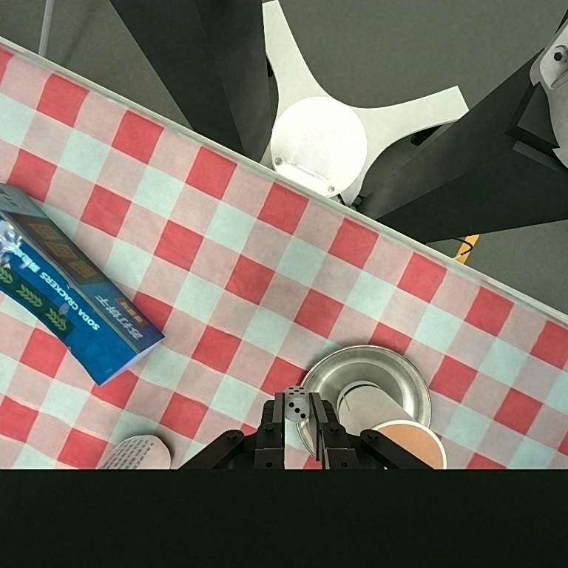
Along the optical axis, the blue cracker box at (100, 341) is offset behind the white die at (293, 404) by 0.05 m.
Along the camera's viewing axis, the point at (255, 146) is 0.67 m out.
Seen from the camera, of the point at (410, 276) and the point at (517, 83) the further one is the point at (517, 83).
The estimated depth of the point at (276, 219) from the camera is 0.26 m.
The distance of the white die at (293, 404) from the blue cracker box at (100, 341) is about 0.17 m.
